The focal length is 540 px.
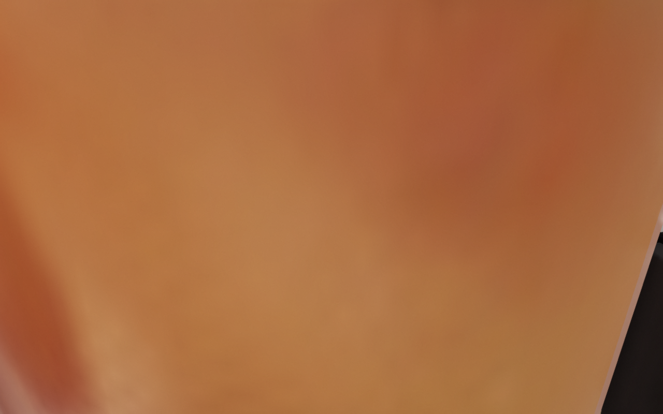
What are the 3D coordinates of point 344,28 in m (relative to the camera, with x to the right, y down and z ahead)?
(0.001, -0.008, 0.025)

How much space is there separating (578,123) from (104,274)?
0.029 m

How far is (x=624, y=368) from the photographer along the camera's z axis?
0.212ft

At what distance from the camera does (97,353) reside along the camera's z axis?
0.036 metres

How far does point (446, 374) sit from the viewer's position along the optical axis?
0.036m

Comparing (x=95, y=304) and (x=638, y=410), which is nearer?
(x=95, y=304)

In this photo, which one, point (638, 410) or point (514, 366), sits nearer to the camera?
point (514, 366)

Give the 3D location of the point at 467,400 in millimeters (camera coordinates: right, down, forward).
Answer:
(9, 13, 38)

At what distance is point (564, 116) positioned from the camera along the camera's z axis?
3.0cm

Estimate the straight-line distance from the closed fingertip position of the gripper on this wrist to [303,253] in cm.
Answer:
3.9

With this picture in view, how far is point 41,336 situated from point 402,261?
2.6 cm

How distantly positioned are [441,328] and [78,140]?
0.024 m

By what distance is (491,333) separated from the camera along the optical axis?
0.116 ft

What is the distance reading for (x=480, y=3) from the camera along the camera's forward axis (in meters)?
0.025

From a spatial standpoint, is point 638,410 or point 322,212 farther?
point 638,410

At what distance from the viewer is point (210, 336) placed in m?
0.033

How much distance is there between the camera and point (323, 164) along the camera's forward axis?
2.8cm

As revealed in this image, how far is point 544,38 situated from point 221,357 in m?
0.026

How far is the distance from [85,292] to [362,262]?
1.7 centimetres

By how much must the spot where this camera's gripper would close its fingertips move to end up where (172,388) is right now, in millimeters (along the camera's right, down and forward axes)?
(-7, -4, -31)

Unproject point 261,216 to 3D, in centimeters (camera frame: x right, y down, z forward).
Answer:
(-0.4, 0.0, 2.9)

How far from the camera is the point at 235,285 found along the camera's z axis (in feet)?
0.102
